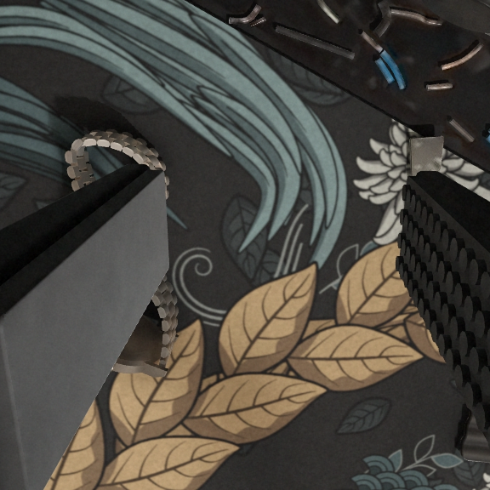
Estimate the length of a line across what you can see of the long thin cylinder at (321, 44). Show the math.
Actual size ≈ 2.8 cm
Endpoints: (276, 28), (353, 56)
Size in pixels = sqrt((353 - 276)^2 + (56 - 28)^2) = 82 px
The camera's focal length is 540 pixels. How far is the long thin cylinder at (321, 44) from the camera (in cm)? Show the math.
Distance = focal length * actual size / size in pixels = 540 * 2.8 / 82 = 18.4 cm
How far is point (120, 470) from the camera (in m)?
0.219
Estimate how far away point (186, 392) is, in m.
0.214
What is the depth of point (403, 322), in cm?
21.7
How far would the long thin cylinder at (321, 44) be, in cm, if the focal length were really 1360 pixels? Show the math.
Distance = focal length * actual size / size in pixels = 1360 * 2.8 / 82 = 46.4 cm
